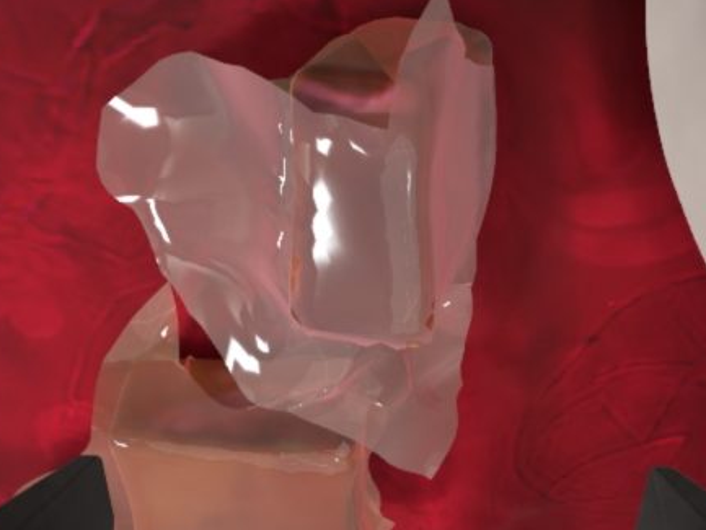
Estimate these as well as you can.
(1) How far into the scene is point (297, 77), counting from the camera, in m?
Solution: 0.14 m
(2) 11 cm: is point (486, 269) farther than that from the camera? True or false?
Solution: true
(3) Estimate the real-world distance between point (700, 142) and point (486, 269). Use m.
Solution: 0.07 m
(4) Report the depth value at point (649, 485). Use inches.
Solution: 4 in
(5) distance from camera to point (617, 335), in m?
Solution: 0.24 m
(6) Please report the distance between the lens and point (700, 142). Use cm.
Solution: 19 cm
